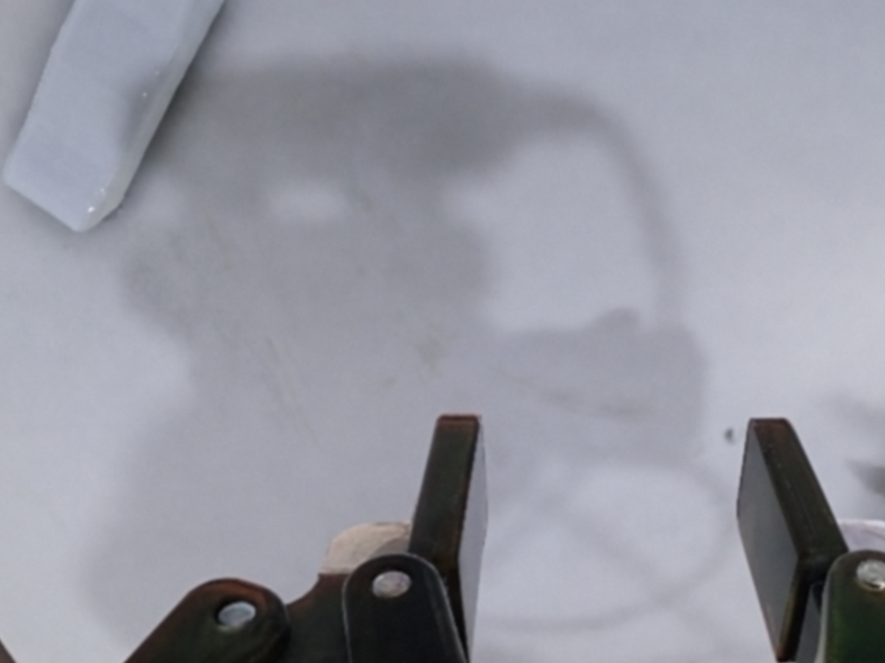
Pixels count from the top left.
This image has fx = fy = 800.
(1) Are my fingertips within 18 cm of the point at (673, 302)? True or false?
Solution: true
